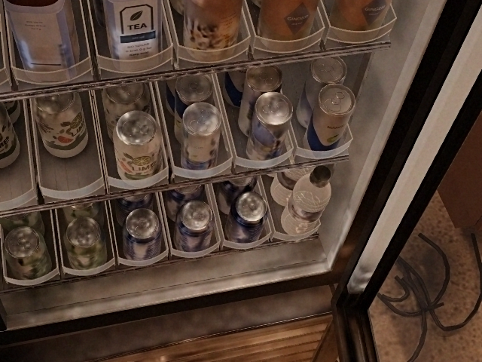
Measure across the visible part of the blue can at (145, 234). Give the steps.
Physical size ≈ 6.4 cm
Opposite edges: (122, 234), (161, 234)
Size in the image = 161 − 122 = 39 px
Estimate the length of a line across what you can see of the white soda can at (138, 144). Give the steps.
Physical size ≈ 6.4 cm
Opposite edges: (113, 146), (161, 144)
Size in the image = √((161 − 113)² + (146 − 144)²) = 48 px
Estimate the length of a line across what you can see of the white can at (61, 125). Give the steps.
Physical size ≈ 6.5 cm
Opposite edges: (39, 130), (85, 120)
Size in the image = √((85 − 39)² + (130 − 120)²) = 47 px
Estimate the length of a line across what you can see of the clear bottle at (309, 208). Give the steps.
Physical size ≈ 6.4 cm
Opposite edges: (289, 198), (321, 214)
Size in the image = √((321 − 289)² + (214 − 198)²) = 36 px
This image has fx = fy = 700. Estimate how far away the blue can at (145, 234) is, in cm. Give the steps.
Distance = focal length × physical size ÷ size in the image = 700 × 6.4 ÷ 39 = 114.9 cm
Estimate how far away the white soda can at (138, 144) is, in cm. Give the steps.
Distance = focal length × physical size ÷ size in the image = 700 × 6.4 ÷ 48 = 93.3 cm
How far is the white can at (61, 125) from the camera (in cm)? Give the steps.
Distance = focal length × physical size ÷ size in the image = 700 × 6.5 ÷ 47 = 96.8 cm
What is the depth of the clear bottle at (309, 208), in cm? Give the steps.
Distance = focal length × physical size ÷ size in the image = 700 × 6.4 ÷ 36 = 124.4 cm
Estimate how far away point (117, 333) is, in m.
1.278
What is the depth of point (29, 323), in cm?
120.4
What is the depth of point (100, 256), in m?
1.160
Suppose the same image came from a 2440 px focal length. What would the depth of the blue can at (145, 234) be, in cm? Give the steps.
Distance = focal length × physical size ÷ size in the image = 2440 × 6.4 ÷ 39 = 400.4 cm
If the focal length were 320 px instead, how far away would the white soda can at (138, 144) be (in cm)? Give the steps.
Distance = focal length × physical size ÷ size in the image = 320 × 6.4 ÷ 48 = 42.7 cm
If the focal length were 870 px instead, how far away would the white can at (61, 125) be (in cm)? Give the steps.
Distance = focal length × physical size ÷ size in the image = 870 × 6.5 ÷ 47 = 120.3 cm
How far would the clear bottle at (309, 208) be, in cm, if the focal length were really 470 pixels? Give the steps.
Distance = focal length × physical size ÷ size in the image = 470 × 6.4 ÷ 36 = 83.6 cm
